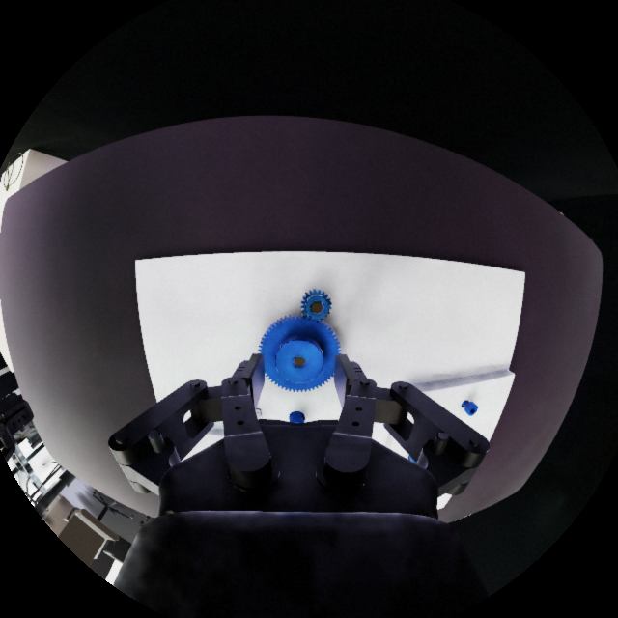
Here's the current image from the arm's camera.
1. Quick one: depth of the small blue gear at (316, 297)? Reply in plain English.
Estimated at 152 millimetres.
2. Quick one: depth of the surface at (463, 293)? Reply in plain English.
Estimated at 176 millimetres.
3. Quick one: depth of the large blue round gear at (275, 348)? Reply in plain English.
Estimated at 168 millimetres.
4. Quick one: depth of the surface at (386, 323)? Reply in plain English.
Estimated at 178 millimetres.
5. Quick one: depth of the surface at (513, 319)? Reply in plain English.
Estimated at 184 millimetres.
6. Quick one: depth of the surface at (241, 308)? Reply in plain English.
Estimated at 172 millimetres.
